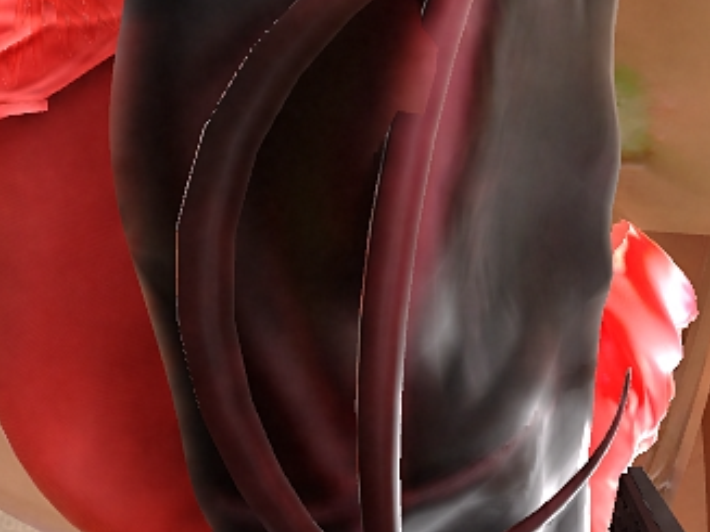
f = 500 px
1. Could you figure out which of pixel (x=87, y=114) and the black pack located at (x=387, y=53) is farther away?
pixel (x=87, y=114)
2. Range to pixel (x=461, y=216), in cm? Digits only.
5.9
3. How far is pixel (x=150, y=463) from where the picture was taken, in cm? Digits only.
15.4
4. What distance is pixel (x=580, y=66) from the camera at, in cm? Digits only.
8.8
